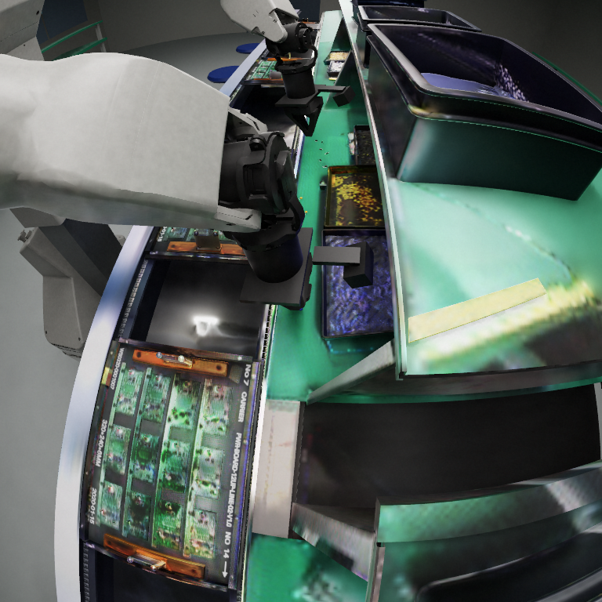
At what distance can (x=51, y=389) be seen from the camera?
103.9 centimetres

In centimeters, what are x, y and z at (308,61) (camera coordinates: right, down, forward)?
(1.3, -42.7, 41.4)

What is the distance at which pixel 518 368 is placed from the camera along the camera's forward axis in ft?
0.54

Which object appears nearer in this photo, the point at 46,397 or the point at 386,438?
the point at 386,438

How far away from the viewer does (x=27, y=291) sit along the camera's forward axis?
4.178ft

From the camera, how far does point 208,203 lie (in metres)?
0.17

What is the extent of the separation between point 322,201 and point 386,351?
38.2 cm

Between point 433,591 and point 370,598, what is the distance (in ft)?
0.12

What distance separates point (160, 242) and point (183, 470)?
372 mm

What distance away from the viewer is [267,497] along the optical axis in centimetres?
31.0

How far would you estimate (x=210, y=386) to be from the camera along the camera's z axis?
0.37 m

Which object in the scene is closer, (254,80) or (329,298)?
(329,298)

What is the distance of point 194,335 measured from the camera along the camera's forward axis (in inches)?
20.57

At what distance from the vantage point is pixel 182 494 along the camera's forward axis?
0.30 m

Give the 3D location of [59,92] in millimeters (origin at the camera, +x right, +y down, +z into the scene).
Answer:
(-119, -102, 87)

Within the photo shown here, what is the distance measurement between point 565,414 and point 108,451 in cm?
65.8

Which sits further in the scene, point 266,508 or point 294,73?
point 294,73
